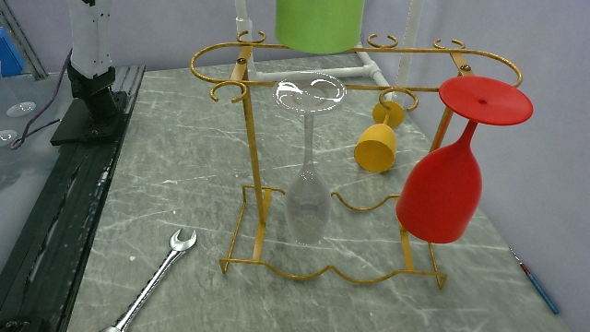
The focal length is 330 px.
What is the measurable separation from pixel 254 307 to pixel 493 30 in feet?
1.921

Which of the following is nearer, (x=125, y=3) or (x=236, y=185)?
(x=236, y=185)

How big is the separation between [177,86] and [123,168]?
0.345 metres

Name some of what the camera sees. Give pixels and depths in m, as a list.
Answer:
- yellow wine glass (371,149): 0.745 m
- gold wine glass rack (236,75): 0.331 m
- red wine glass (457,192): 0.331 m
- silver wrench (182,245): 0.565 m
- clear wine glass (304,198): 0.368 m

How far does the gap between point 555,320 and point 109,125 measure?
931mm

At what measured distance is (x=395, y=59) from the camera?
923 millimetres

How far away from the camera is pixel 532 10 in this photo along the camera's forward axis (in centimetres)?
47.4

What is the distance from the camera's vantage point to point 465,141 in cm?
31.9

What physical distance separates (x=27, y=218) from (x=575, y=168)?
34.90 inches

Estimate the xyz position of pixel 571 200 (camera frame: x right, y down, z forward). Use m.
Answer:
(0.370, 0.046, 0.446)

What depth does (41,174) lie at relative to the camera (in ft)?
2.298

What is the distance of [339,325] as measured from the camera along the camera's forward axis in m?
0.478

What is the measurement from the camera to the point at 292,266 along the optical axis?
547mm

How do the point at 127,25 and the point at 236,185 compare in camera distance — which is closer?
the point at 236,185

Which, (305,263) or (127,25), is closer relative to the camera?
(305,263)

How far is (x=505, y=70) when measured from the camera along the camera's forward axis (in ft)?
1.754

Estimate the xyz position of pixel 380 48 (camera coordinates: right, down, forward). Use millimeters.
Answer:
(94, -130, 368)

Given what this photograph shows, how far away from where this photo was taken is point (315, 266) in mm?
545
